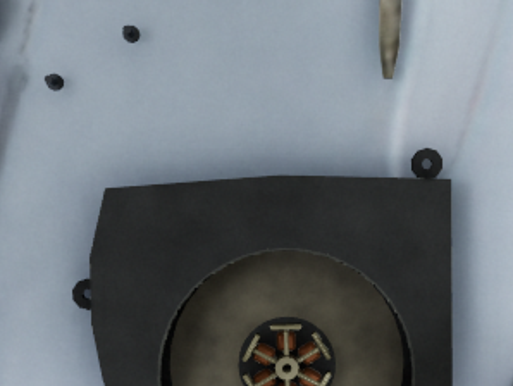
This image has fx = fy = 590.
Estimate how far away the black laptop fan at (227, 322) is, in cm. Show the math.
Physical size ≈ 8.6 cm
Edge pixels: (91, 322), (452, 322)
Size in pixels = 452 − 91 = 361 px
Distance from the camera = focal length × physical size / size in pixels = 590 × 8.6 / 361 = 14.1 cm
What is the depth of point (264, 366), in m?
0.152
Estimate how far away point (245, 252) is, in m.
0.139
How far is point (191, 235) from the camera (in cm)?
13.9
